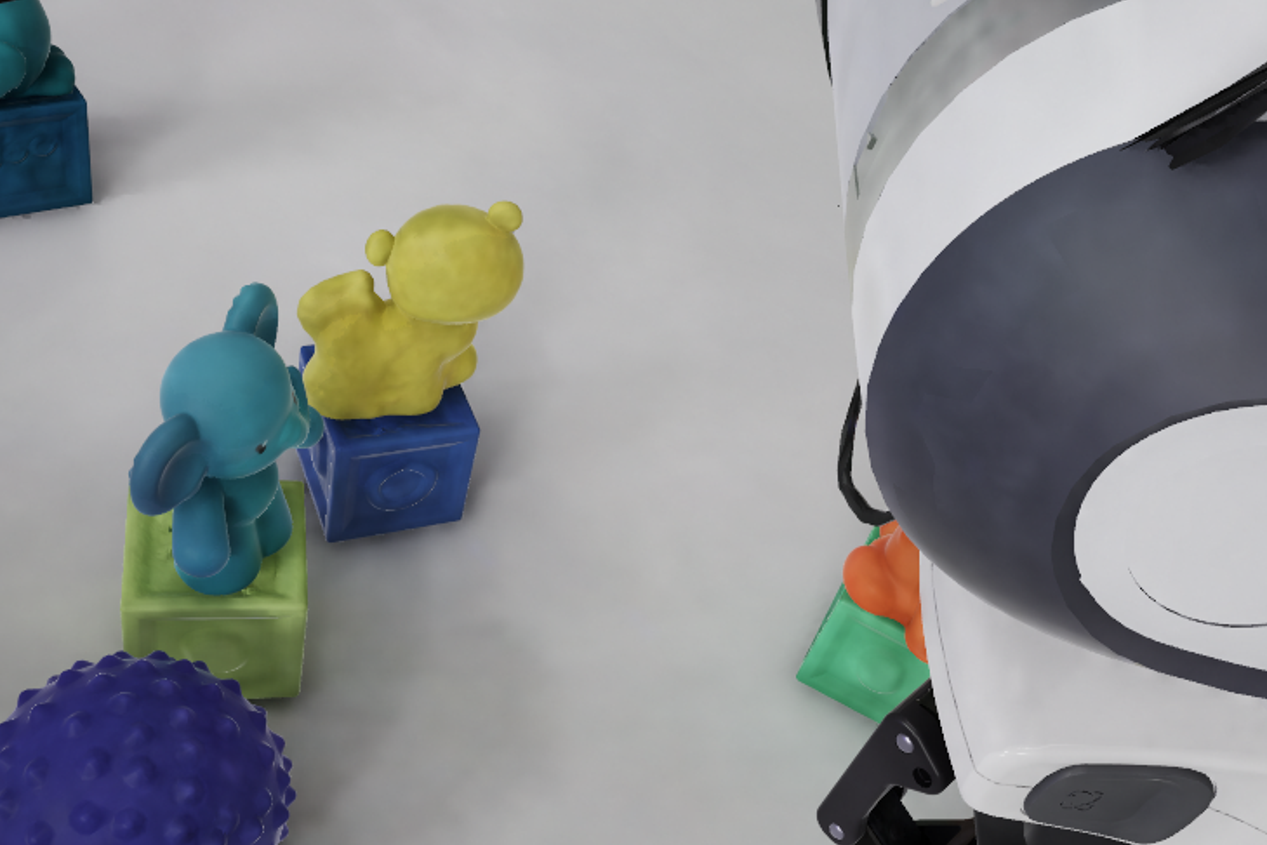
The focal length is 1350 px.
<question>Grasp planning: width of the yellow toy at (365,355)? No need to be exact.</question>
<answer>approximately 3 inches</answer>
